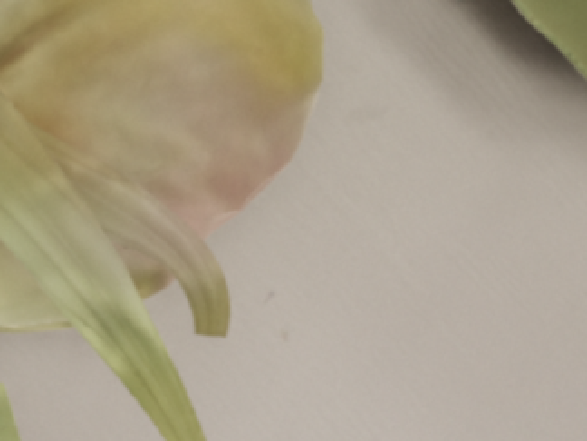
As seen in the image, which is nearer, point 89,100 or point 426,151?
point 89,100

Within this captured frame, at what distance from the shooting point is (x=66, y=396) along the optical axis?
528 mm

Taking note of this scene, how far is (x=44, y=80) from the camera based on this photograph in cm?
41.8

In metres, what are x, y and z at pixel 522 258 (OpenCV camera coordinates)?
(0.091, 0.015, 0.561)

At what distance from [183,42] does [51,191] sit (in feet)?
0.228

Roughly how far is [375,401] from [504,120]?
12.4 cm

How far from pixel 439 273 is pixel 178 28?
0.172 meters

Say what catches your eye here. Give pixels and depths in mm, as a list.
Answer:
- tied light green bag [2, 33]: 422 mm

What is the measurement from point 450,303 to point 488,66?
0.315 ft

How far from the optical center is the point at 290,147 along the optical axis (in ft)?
1.575

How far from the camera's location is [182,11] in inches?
17.24

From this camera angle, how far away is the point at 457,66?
1.820 feet

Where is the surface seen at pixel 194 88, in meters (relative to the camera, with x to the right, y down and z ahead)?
(-0.032, -0.042, 0.437)

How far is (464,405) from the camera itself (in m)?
0.558

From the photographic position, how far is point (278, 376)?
544 mm

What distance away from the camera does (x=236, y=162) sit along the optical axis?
462mm

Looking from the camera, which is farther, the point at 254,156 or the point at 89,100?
the point at 254,156
